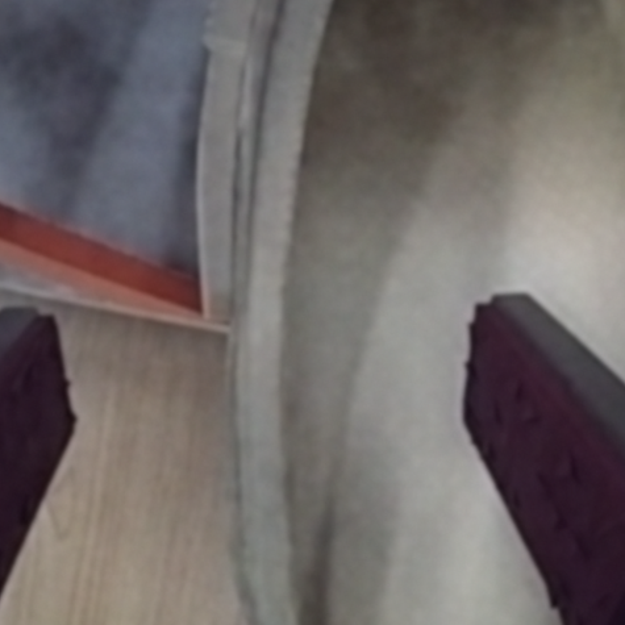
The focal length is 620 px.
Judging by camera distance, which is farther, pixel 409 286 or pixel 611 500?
pixel 409 286

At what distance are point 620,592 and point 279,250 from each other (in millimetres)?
61

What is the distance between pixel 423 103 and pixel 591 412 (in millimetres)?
99

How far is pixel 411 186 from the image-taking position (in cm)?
12.2

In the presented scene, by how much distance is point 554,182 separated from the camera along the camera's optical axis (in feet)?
0.377

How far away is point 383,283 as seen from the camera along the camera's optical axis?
0.377 ft

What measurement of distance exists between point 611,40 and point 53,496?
192mm

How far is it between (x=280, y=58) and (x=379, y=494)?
0.072 metres

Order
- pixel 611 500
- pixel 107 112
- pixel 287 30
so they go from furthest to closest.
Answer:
1. pixel 107 112
2. pixel 287 30
3. pixel 611 500

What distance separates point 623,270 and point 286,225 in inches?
2.55

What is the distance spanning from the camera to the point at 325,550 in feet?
0.322

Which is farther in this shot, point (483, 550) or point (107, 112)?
point (107, 112)

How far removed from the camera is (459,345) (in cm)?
11.1

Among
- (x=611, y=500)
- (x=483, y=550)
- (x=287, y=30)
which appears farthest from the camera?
(x=483, y=550)

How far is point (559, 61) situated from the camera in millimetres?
125

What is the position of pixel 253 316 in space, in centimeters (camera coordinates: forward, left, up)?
(8.5, 0.8, -0.1)

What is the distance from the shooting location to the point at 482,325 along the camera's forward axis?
2.69 inches

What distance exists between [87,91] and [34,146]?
2.7 cm

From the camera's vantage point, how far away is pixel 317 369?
108mm

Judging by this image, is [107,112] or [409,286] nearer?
[409,286]

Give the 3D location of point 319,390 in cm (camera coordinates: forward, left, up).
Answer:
(10.7, -0.1, -1.4)

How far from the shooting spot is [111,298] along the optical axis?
0.500 feet

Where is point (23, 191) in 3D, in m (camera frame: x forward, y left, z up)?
(0.190, 0.099, 0.040)
